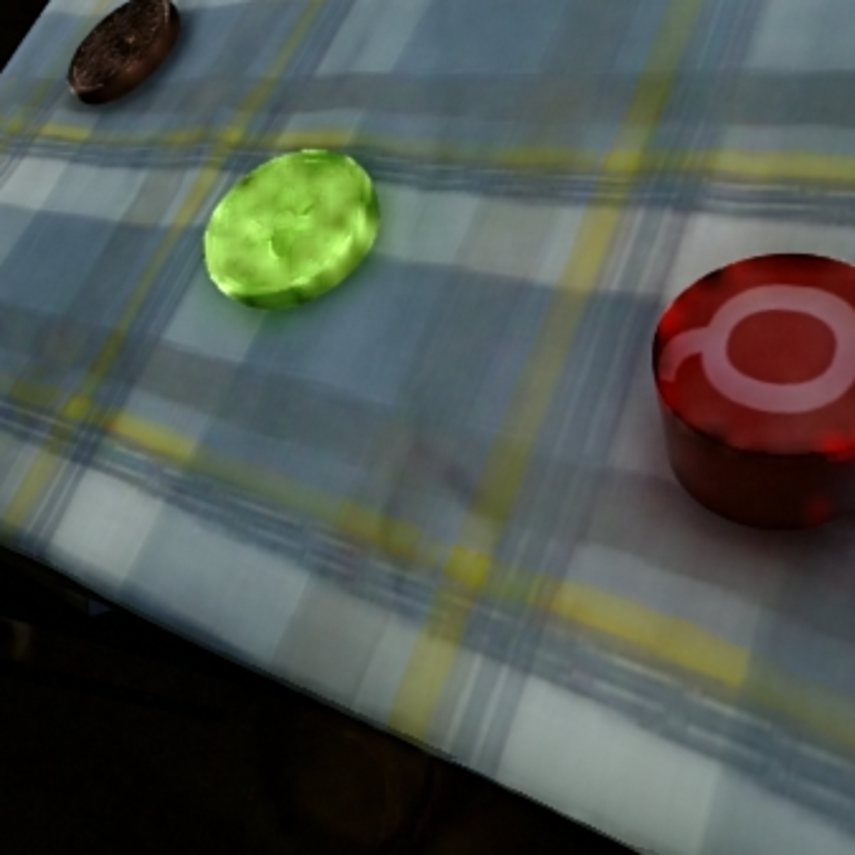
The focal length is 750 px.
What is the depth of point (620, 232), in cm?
14.5
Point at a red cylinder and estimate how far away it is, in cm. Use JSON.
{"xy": [813, 409], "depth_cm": 8.8}
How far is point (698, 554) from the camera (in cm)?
11.2
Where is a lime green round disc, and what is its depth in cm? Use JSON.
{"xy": [265, 242], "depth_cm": 17.9}
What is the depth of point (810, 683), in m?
0.10
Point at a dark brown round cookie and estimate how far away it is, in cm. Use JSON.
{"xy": [140, 49], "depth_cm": 25.0}
